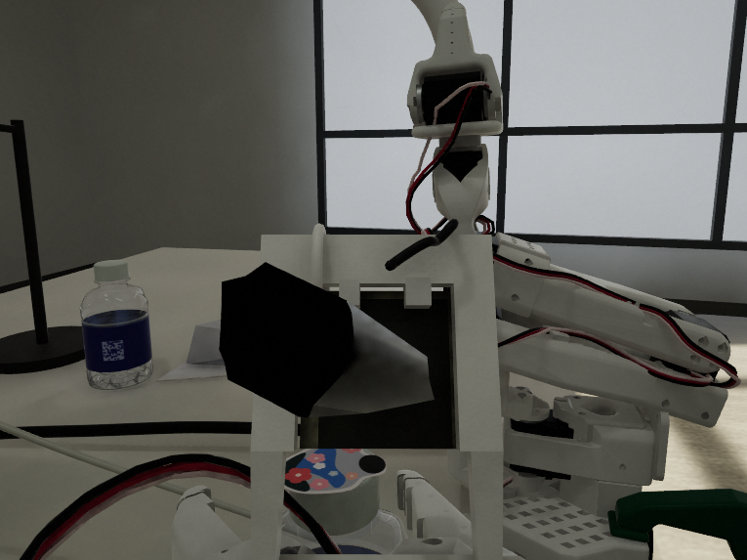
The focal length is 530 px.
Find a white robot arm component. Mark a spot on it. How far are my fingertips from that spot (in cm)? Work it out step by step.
Where the fingertips would meet: pixel (357, 479), depth ≈ 19.0 cm
White robot arm component: pixel (462, 56), depth ≈ 27.4 cm
Ahead = object depth − fingertip depth = 27.4 − 19.0 = 8.4 cm
Right of the fingertips ≈ 5.2 cm
Down from the fingertips ≈ -18.1 cm
Distance = √(ahead² + right² + down²) = √(8.4² + 5.2² + (-18.1)²) = 20.6 cm
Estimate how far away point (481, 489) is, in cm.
9.8
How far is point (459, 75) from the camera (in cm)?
27.3
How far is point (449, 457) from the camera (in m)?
0.320
